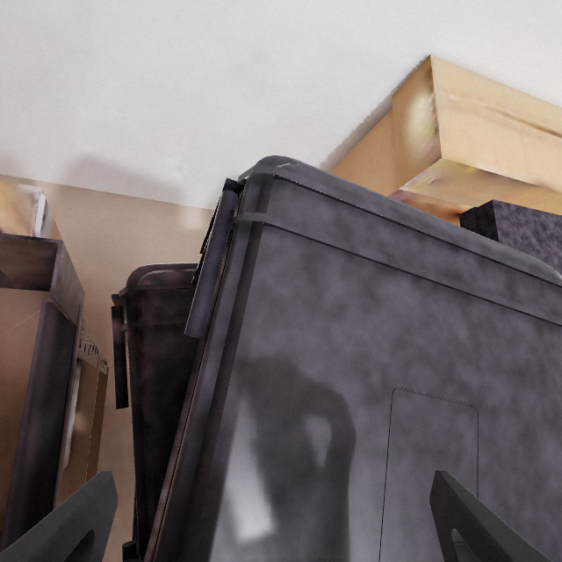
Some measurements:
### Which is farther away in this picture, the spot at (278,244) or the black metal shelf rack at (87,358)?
The more distant is the black metal shelf rack at (87,358).

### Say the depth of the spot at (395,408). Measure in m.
Somewhere near 0.162 m.

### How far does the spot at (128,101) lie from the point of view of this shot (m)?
Looks like 0.783 m.

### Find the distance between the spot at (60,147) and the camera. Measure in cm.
Its depth is about 93.5 cm.

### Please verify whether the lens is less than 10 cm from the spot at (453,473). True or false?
false

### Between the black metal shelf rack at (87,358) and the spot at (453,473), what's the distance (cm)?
About 42.0 cm apart.

